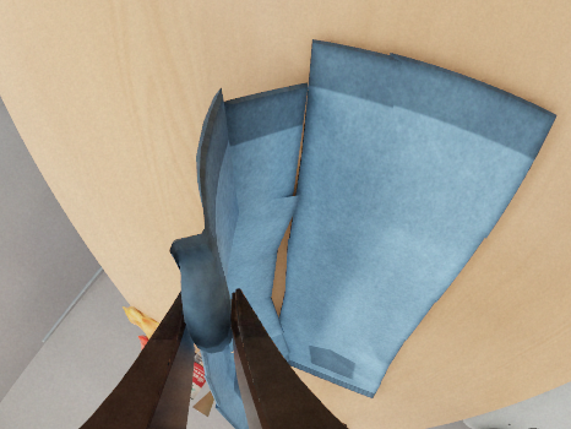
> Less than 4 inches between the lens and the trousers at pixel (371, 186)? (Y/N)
N
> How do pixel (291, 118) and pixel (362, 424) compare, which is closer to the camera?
Pixel (291, 118)
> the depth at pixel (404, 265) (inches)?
Roughly 8.4 inches
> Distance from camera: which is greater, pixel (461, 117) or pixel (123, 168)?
Pixel (123, 168)
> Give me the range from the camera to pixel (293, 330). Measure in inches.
Roughly 15.2 inches
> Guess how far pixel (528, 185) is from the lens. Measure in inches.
Roughly 5.4 inches
